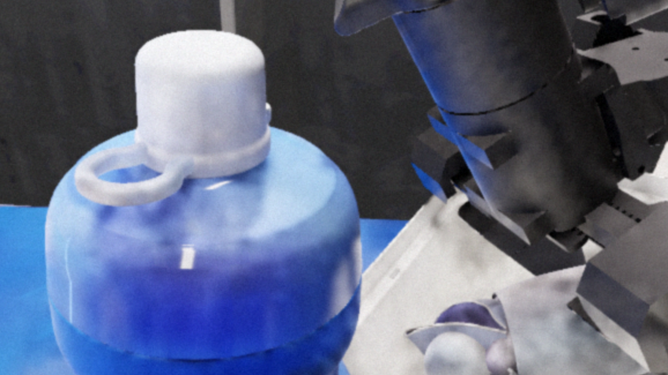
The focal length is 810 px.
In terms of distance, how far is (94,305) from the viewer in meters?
0.154

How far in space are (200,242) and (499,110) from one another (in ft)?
0.568

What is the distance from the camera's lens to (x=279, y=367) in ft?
0.526

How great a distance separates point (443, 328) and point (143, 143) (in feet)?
0.756

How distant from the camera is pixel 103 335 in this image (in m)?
0.156

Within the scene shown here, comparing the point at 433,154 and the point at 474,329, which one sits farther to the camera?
the point at 433,154

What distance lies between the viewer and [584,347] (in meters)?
0.347

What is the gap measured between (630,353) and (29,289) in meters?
0.309

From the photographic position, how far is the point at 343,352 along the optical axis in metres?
0.177

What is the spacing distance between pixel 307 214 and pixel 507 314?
0.214 metres

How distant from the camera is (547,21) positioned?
286 millimetres

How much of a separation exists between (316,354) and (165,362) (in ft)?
0.101

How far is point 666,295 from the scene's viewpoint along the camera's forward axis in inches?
10.53

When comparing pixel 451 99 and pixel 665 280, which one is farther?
pixel 451 99

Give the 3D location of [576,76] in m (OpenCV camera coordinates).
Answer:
(0.090, -0.041, 0.301)

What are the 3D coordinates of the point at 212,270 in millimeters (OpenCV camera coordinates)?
(-22, 15, 148)

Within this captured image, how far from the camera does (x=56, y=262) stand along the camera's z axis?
0.160m

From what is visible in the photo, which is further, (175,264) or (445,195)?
(445,195)

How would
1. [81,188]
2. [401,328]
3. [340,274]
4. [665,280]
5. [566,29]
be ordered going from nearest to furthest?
[81,188] < [340,274] < [665,280] < [566,29] < [401,328]

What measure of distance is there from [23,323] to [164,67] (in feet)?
1.001

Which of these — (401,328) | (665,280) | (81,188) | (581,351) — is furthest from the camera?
(401,328)

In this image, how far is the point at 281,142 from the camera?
0.179 metres

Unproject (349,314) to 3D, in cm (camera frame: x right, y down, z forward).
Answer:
(0.3, 2.7, 17.4)
